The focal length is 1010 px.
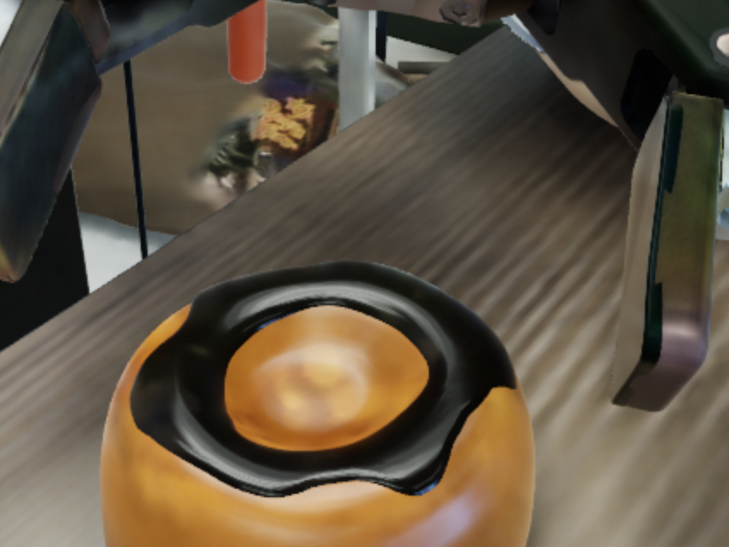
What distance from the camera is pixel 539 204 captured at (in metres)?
0.219

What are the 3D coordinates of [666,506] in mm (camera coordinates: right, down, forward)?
(45, 35, 156)

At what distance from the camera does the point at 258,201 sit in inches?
8.46

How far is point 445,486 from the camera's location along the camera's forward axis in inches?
4.80

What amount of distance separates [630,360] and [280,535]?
48 mm

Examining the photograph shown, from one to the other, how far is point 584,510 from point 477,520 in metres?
0.036

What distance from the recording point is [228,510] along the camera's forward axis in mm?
118

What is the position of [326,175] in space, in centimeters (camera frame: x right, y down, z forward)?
(-0.8, -2.2, 22.4)

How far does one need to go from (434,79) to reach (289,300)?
132 mm

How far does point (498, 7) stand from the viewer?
161mm

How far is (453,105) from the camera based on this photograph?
0.254m

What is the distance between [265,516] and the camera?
0.385 feet

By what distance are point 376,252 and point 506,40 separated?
11.1cm

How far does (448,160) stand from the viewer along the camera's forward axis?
0.232 meters

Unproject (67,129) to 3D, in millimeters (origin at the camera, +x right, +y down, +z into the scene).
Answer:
(-46, -22, 153)

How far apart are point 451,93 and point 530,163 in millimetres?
37

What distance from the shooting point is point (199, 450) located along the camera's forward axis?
122 millimetres
